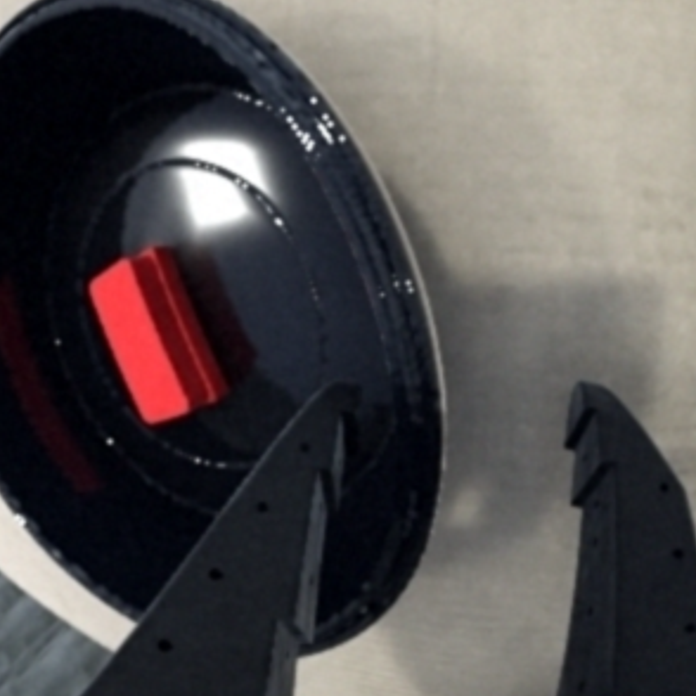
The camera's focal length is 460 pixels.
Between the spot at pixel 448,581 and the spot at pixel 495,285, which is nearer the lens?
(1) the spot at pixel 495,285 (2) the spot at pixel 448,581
(1)
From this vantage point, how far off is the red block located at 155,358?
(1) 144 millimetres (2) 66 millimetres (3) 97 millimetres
(3)
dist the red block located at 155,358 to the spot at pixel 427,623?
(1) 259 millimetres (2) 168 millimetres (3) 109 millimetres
(3)
